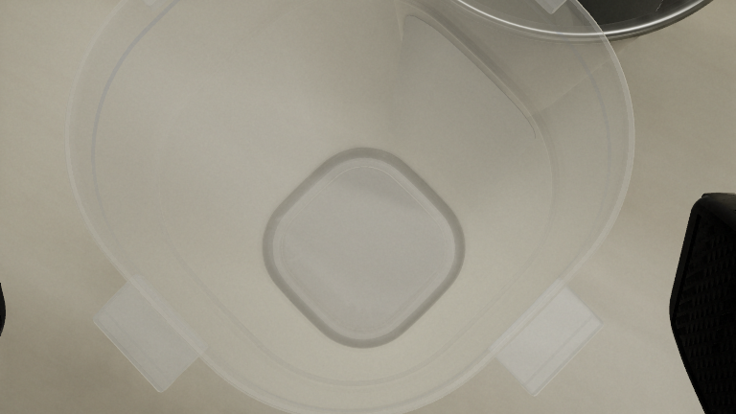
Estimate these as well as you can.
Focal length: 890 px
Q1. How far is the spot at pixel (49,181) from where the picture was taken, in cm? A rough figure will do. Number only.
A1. 30

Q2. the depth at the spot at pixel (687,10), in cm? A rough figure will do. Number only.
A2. 17

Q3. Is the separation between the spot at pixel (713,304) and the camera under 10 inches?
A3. yes

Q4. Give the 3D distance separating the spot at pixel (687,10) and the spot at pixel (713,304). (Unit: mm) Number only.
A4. 76

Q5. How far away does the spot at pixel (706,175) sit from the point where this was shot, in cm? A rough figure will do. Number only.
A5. 29

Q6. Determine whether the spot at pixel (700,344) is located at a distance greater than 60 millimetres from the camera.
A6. yes

